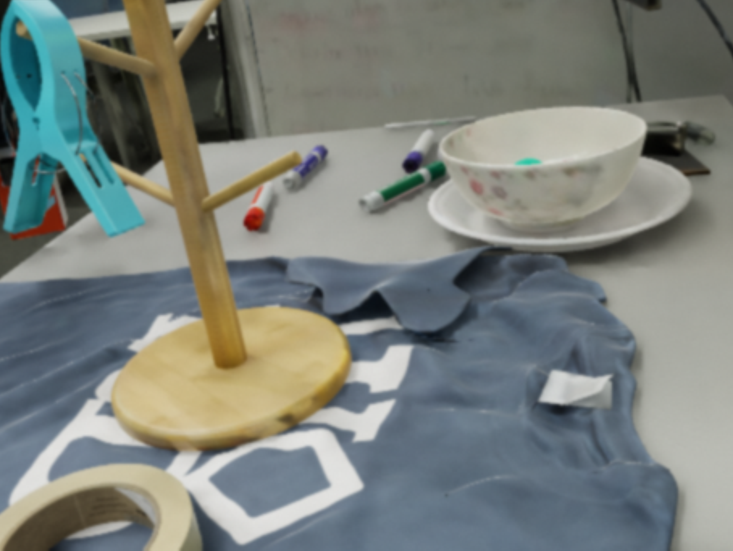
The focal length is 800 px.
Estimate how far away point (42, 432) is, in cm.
53.0
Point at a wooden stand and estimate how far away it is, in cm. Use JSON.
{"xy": [233, 398], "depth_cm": 50.8}
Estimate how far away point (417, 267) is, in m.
0.62
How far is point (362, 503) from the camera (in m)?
0.42
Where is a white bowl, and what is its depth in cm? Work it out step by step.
Pixel: (569, 193)
Opposite edges: (452, 180), (639, 156)
Size in pixels = √((639 - 452)² + (180 - 156)²) = 189 px
Real size ≈ 15.4 cm
Depth = focal length × real size / size in pixels = 800 × 15.4 / 189 = 65.2 cm
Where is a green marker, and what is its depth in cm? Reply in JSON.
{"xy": [393, 191], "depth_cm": 83.4}
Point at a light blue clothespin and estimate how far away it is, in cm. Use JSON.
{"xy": [52, 97], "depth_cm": 39.2}
